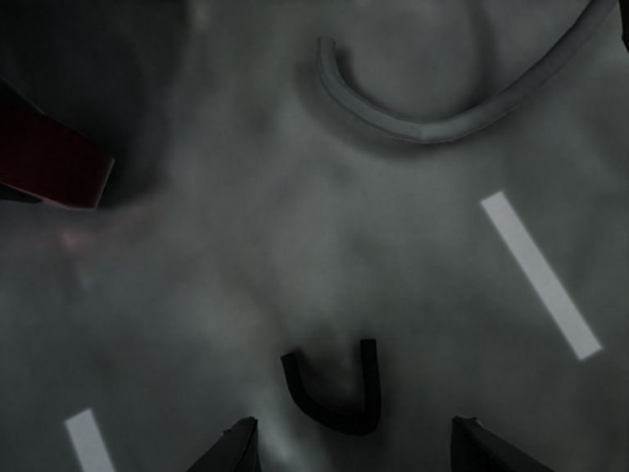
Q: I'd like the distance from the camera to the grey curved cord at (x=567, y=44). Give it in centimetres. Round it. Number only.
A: 11
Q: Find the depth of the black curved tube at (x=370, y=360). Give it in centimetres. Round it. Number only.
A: 12
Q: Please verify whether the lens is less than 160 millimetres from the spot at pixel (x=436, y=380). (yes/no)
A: yes
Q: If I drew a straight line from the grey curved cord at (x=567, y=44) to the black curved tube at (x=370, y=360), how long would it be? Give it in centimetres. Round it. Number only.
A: 10
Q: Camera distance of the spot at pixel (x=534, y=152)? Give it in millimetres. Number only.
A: 135
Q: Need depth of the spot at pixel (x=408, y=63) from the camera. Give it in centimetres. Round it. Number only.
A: 14
